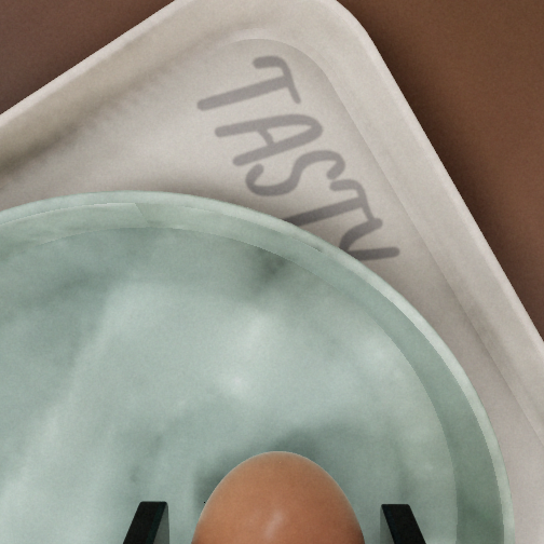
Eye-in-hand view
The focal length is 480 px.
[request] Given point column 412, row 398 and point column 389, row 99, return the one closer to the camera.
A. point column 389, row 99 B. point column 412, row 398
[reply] A
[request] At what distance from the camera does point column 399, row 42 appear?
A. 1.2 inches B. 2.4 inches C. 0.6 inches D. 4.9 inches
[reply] D
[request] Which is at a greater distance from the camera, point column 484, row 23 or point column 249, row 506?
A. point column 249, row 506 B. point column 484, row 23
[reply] B
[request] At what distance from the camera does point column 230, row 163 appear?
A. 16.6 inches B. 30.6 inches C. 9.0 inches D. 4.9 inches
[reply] D
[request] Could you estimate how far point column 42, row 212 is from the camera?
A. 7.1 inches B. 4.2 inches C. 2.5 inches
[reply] B
